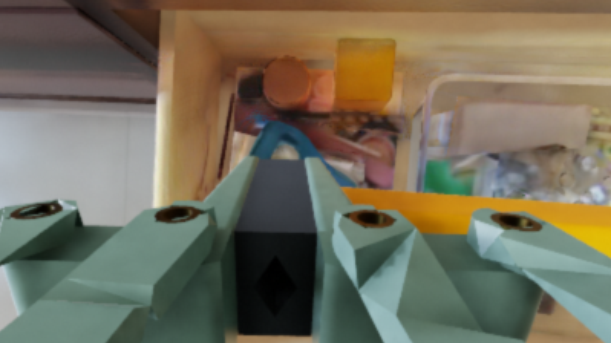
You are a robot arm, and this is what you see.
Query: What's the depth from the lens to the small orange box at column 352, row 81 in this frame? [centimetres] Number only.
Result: 31.2
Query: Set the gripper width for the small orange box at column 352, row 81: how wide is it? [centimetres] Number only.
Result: 5.4
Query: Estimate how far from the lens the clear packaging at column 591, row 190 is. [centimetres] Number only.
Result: 30.9
